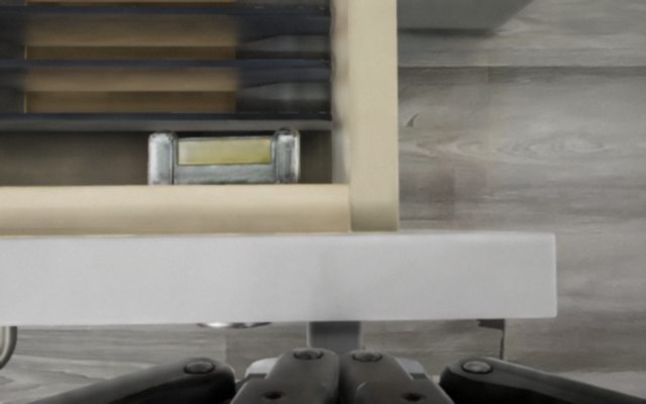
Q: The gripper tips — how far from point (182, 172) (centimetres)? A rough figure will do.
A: 6 centimetres
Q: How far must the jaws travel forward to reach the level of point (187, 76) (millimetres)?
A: 62 millimetres
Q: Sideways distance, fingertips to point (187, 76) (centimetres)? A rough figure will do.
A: left 5 centimetres
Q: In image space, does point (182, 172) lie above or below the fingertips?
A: above
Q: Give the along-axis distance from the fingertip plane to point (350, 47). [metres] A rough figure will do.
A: 0.01 metres
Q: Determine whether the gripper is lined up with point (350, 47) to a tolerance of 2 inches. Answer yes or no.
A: no
